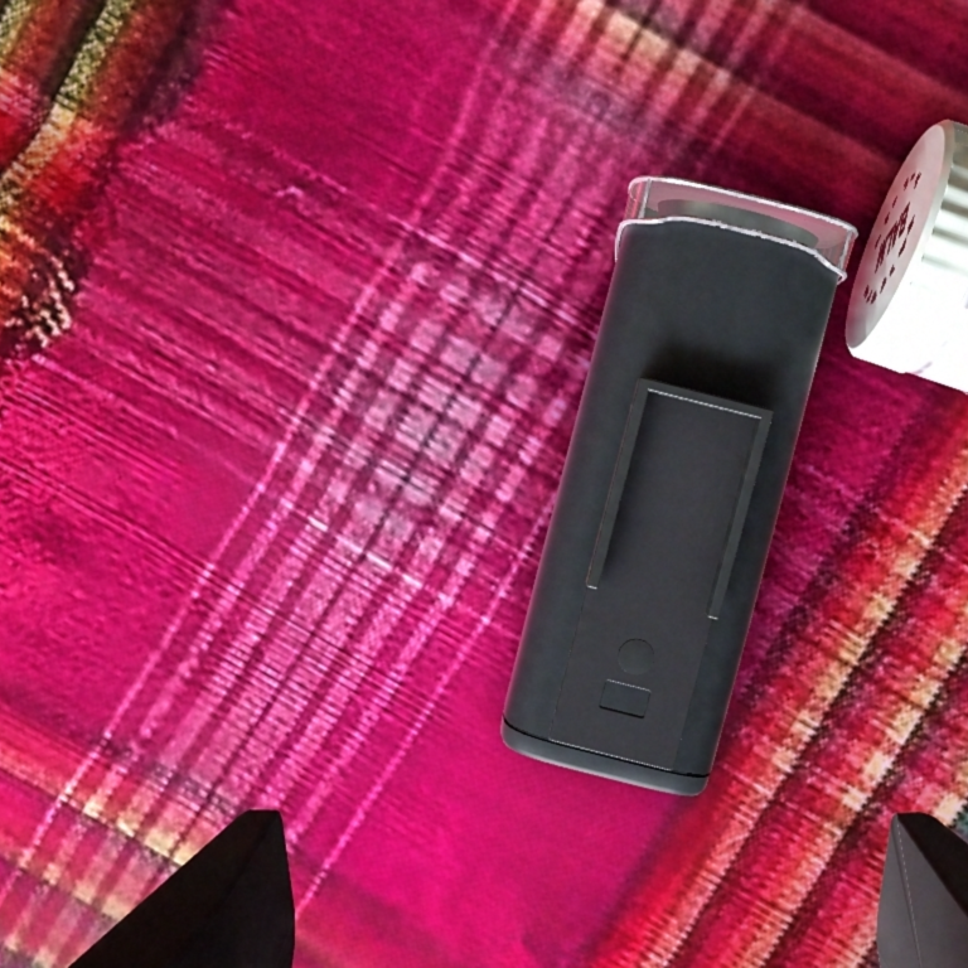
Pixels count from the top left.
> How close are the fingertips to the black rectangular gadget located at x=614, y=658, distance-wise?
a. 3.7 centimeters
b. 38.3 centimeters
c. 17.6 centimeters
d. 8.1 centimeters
a. 3.7 centimeters
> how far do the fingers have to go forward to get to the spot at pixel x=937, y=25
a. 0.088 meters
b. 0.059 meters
a. 0.088 meters
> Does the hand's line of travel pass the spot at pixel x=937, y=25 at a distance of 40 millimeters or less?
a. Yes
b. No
b. No
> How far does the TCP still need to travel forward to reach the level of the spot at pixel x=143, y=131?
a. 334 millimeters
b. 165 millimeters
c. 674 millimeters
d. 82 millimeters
d. 82 millimeters
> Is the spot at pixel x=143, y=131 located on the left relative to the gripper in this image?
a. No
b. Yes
b. Yes
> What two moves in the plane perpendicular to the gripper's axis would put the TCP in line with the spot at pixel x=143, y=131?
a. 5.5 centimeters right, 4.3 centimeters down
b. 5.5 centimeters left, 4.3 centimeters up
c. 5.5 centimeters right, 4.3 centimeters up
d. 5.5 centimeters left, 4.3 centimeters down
b. 5.5 centimeters left, 4.3 centimeters up
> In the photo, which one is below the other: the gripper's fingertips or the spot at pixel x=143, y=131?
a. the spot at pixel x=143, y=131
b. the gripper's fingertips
b. the gripper's fingertips
